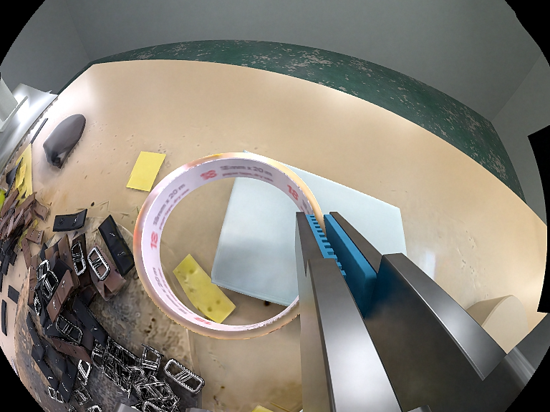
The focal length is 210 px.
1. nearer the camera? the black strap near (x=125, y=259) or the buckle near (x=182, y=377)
buckle
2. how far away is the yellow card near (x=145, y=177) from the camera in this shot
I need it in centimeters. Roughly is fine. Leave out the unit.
21
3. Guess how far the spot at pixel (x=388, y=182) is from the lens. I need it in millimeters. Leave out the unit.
229
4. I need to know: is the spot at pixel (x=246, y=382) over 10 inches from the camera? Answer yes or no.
No.
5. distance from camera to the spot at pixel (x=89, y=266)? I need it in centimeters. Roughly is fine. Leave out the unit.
15
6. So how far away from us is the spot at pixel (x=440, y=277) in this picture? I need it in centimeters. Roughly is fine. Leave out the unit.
18
